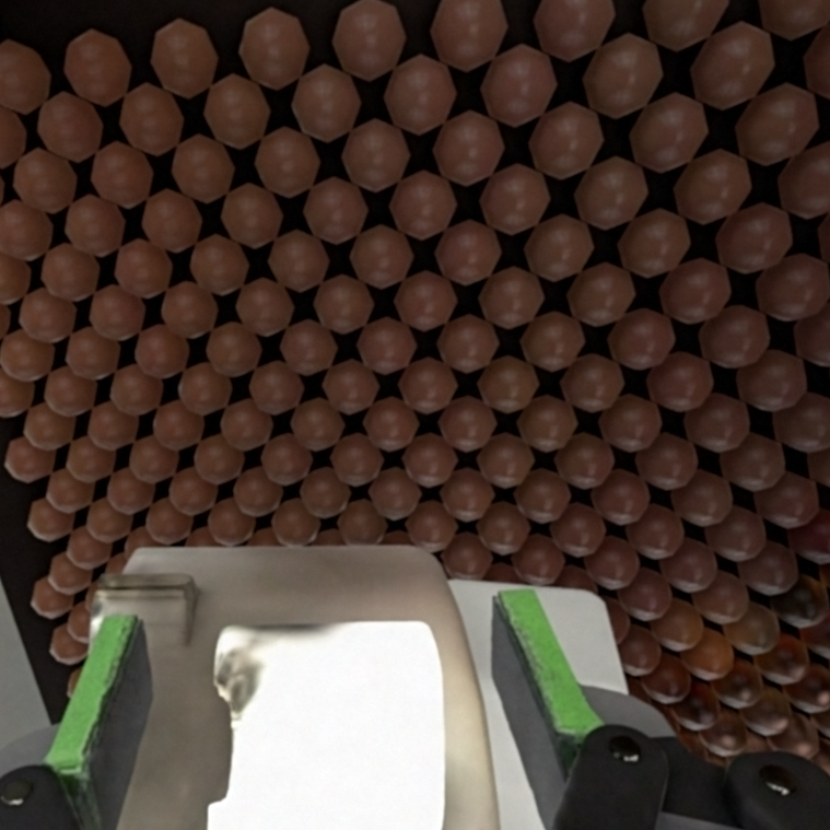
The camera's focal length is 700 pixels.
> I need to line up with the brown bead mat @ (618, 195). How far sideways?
3.2 in right
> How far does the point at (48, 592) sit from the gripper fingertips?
7.5 in
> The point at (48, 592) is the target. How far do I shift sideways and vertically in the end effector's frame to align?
4.5 in left / 3.2 in down
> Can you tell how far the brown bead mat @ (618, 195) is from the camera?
7.3 in
